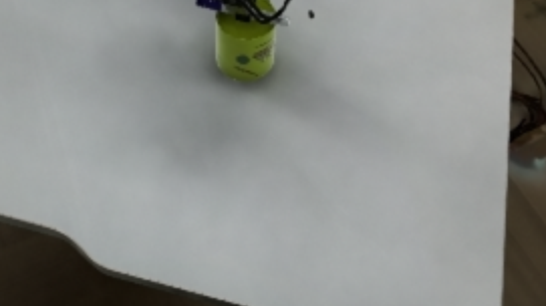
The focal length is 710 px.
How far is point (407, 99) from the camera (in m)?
1.01
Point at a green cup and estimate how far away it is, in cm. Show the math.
Pixel: (234, 43)
Edges: (216, 46), (273, 46)
Size in the image = 273 - 216 = 57 px
Real size ~ 8.1 cm
Distance from the camera = focal length * real size / size in the image = 710 * 8.1 / 57 = 100.9 cm
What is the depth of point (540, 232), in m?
1.66
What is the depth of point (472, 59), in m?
1.06
